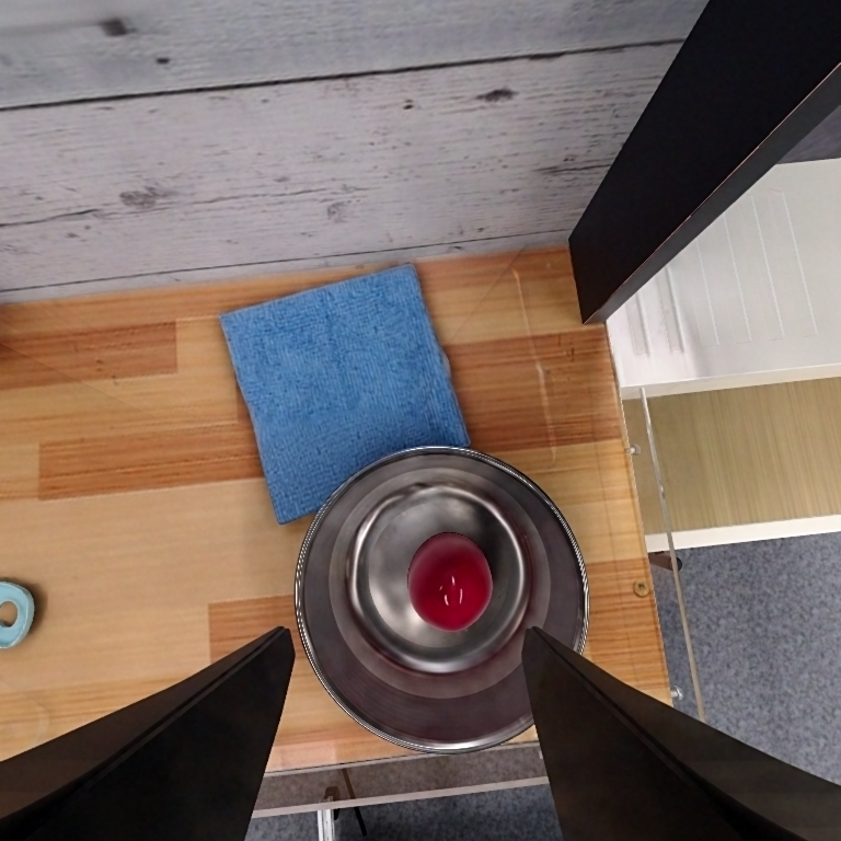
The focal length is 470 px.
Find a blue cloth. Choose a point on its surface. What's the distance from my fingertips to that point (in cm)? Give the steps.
Where the fingertips would meet: pixel (407, 639), depth: about 11.2 cm
Blue cloth: pixel (315, 356), depth: about 23.8 cm
Forward = object depth - fingertip depth = 23.8 - 11.2 = 12.6 cm
Right of the fingertips: about -5.0 cm
Down from the fingertips: about -8.5 cm
Distance = sqrt(forward^2 + right^2 + down^2) = sqrt(12.6^2 + (-5.0)^2 + (-8.5)^2) = 16.0 cm
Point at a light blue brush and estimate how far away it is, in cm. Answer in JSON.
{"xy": [22, 594], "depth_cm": 22.5}
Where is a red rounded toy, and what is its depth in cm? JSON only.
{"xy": [454, 559], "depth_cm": 19.4}
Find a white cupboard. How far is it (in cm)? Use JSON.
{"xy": [709, 537], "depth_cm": 34.4}
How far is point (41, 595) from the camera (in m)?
0.229
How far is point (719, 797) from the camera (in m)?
0.043
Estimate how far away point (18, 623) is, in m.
0.223
